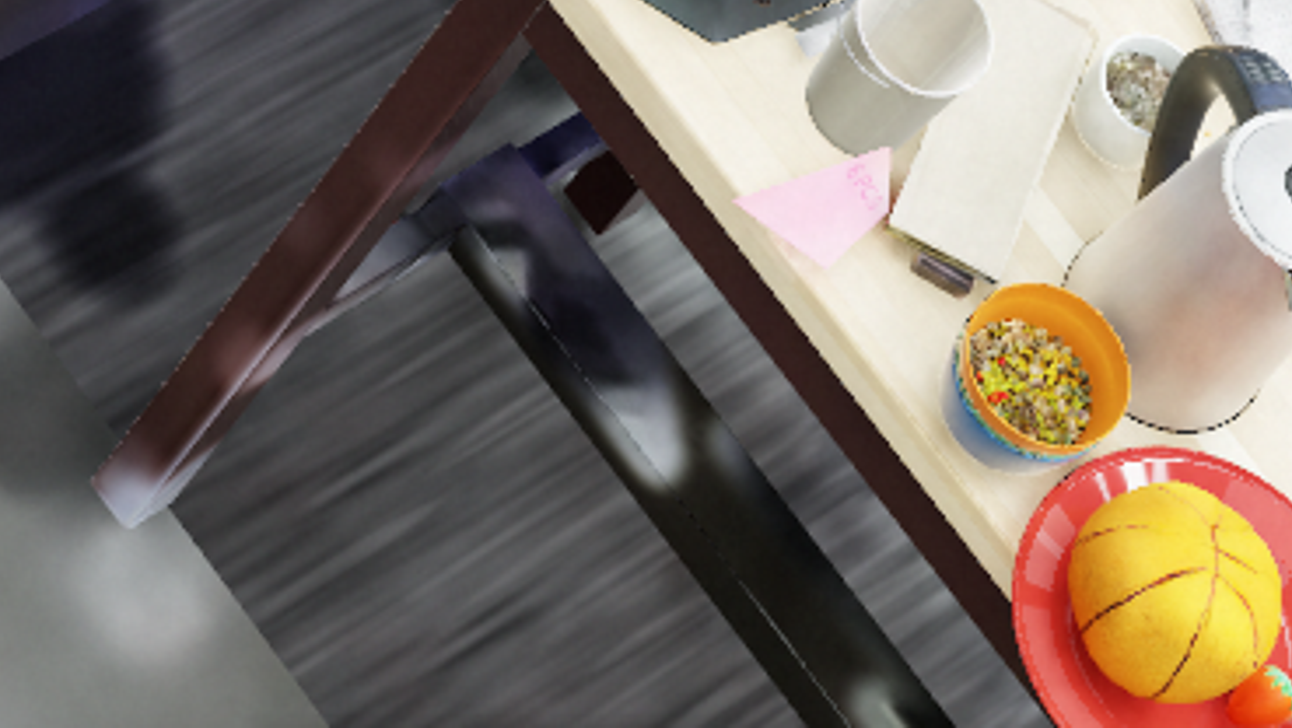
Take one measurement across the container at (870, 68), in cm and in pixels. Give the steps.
Real span ≈ 8.8 cm
Edges: (847, 14), (941, 108)
Apparent span = √((941 - 847)² + (108 - 14)²) = 133 px
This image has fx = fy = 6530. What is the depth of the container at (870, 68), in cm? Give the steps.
Distance from the camera = focal length × real span / apparent span = 6530 × 8.8 / 133 = 432.1 cm
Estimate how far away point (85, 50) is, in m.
5.318
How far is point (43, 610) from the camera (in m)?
5.065
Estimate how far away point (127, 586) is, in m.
5.106
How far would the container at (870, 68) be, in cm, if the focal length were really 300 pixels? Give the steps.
Distance from the camera = focal length × real span / apparent span = 300 × 8.8 / 133 = 19.8 cm
